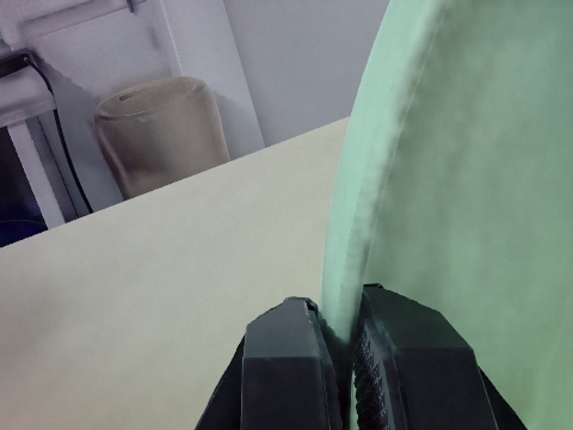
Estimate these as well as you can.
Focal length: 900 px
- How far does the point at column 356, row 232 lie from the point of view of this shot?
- approx. 8.5 cm
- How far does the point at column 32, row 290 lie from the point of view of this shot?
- approx. 64.7 cm
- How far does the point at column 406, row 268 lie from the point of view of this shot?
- approx. 12.2 cm
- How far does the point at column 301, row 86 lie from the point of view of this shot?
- approx. 171.7 cm
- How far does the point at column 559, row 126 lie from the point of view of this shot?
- approx. 12.9 cm
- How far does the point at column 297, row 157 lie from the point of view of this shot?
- approx. 75.1 cm
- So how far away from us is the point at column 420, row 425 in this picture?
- approx. 6.5 cm
